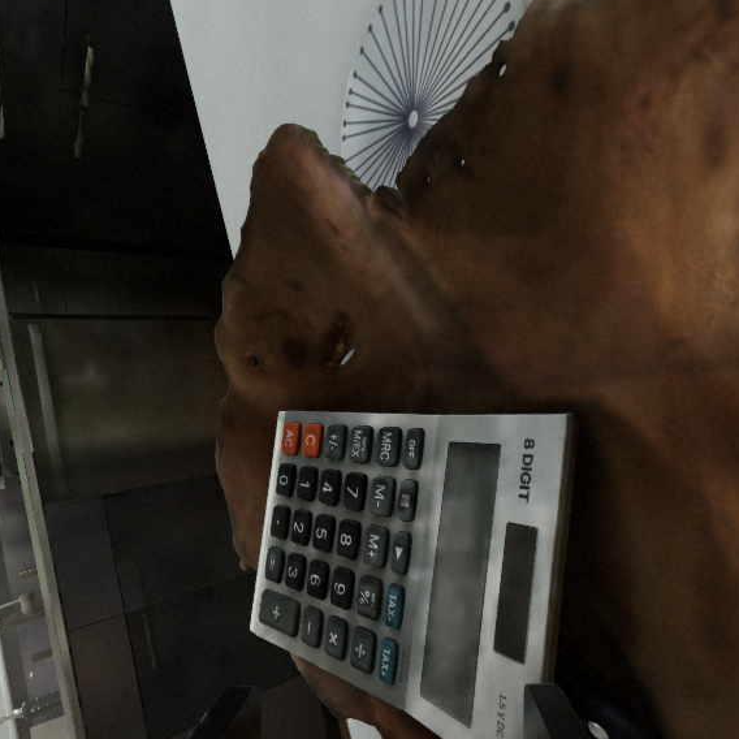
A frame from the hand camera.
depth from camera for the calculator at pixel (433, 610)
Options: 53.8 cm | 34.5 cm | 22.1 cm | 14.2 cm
14.2 cm

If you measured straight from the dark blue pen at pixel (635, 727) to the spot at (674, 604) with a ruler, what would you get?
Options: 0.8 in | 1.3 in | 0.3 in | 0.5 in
1.3 in

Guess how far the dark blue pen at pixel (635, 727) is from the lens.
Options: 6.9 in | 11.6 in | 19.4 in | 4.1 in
4.1 in

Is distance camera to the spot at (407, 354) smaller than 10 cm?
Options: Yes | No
No

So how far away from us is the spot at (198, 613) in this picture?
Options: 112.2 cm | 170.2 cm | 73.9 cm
170.2 cm

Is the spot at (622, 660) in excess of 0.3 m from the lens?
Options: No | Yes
No

